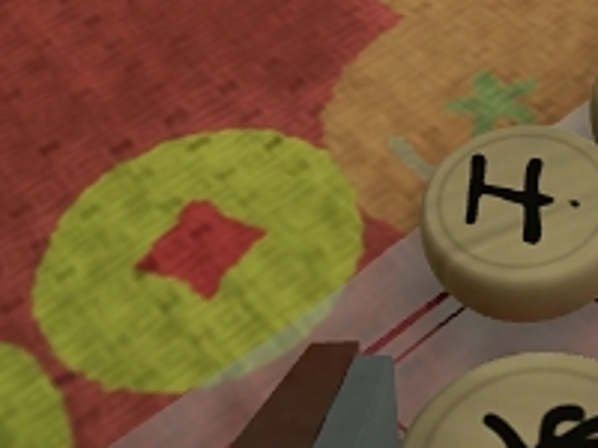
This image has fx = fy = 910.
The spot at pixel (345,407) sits 66 mm from the camera.
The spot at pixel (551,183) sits 116 mm from the camera.
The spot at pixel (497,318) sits 115 mm from the camera.
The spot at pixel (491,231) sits 114 mm from the camera.
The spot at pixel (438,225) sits 117 mm from the camera.
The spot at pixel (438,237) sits 116 mm from the camera.
